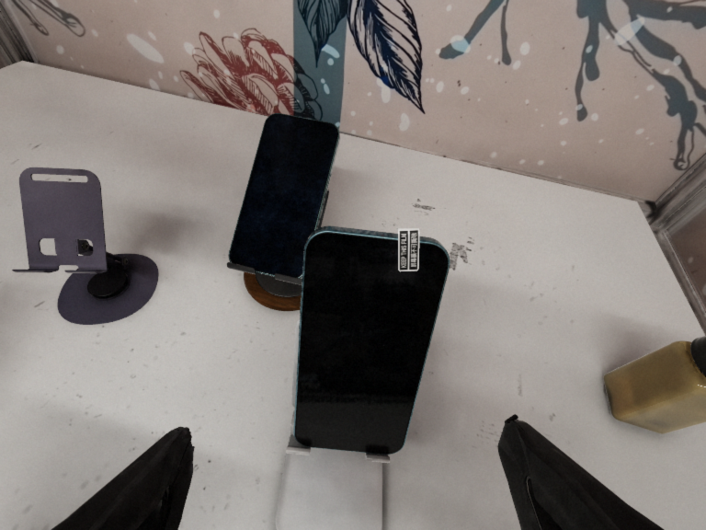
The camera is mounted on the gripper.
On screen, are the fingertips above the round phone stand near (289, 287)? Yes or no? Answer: no
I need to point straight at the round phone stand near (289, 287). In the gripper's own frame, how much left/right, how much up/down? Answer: left 5.9 centimeters, then down 7.3 centimeters
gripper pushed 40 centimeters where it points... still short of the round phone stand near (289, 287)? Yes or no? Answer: no
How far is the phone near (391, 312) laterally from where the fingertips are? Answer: right 2.3 centimeters
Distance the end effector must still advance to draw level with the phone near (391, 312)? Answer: approximately 7.7 centimeters
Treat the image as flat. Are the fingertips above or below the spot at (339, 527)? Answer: above
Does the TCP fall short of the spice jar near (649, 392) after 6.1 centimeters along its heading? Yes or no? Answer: yes
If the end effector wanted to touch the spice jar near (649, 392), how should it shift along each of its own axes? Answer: right 24.1 centimeters, then down 11.5 centimeters, then forward 12.1 centimeters
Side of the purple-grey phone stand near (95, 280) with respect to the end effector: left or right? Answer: left
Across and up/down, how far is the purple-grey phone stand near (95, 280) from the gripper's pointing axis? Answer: left 24.4 centimeters, then down 5.9 centimeters
